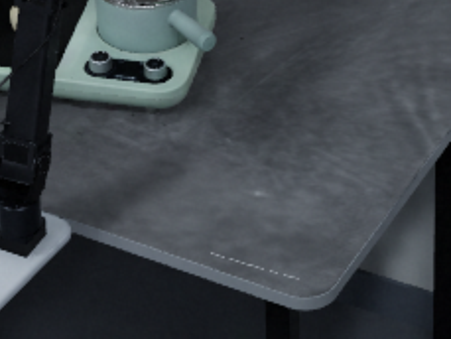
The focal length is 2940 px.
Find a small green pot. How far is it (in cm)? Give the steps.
Location: (158, 34)
Opposite edges: (96, 14), (196, 18)
Size in pixels = sqrt((196 - 96)^2 + (18 - 14)^2) = 100 px
Actual size ≈ 15.8 cm
Distance from the camera = focal length * actual size / size in pixels = 2940 * 15.8 / 100 = 464.5 cm
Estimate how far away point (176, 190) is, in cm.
426.9
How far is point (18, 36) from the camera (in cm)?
409.1
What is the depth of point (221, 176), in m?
4.287
